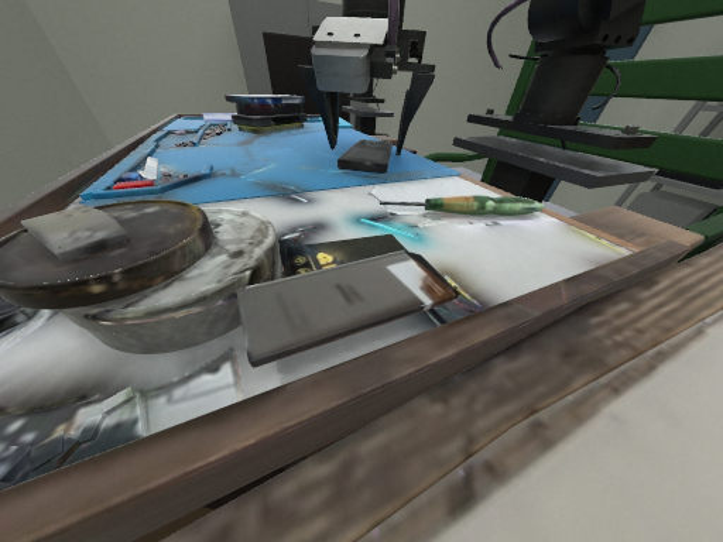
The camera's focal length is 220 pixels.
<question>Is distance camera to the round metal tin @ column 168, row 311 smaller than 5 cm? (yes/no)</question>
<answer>no</answer>
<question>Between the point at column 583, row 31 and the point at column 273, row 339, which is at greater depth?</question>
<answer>point at column 583, row 31</answer>
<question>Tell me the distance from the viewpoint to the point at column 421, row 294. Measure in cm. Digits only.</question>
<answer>7.7</answer>
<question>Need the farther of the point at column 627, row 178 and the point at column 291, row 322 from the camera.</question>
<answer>point at column 627, row 178</answer>
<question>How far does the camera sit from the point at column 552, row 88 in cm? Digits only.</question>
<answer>23.9</answer>
